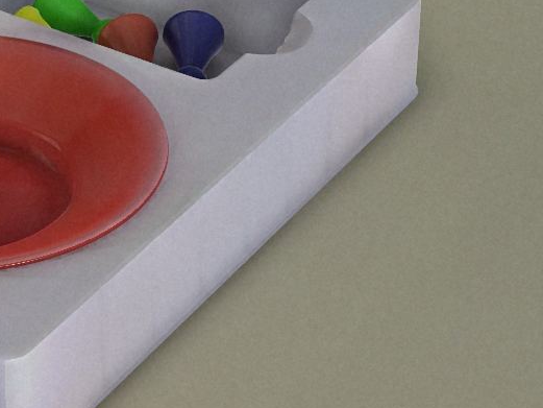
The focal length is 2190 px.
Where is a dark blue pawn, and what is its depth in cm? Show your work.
Position in the image: (186, 46)
Edge pixels: (178, 67), (204, 12)
Size in pixels = sqrt((204 - 178)^2 + (67 - 12)^2) = 61 px
Physical size ≈ 1.7 cm
Depth = focal length * physical size / size in pixels = 2190 * 1.7 / 61 = 61.0 cm
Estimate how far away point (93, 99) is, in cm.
54.4
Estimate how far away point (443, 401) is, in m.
0.492
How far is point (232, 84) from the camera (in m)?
0.546
